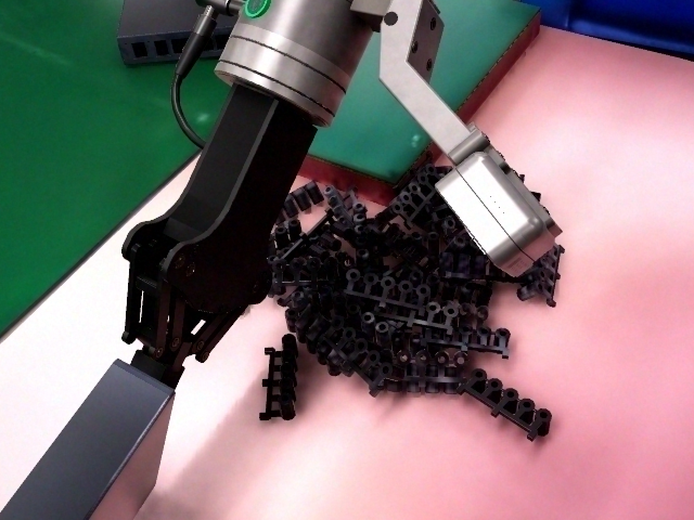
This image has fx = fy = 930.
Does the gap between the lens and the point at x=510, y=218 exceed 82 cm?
No
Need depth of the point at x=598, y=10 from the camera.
The distance from the camera to the point at x=598, y=10 is 70.9 cm.
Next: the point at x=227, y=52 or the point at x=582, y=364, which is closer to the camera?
Between the point at x=227, y=52 and the point at x=582, y=364, the one that comes first in depth is the point at x=227, y=52.
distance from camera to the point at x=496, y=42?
The camera is separated from the point at x=496, y=42 by 67.8 cm.
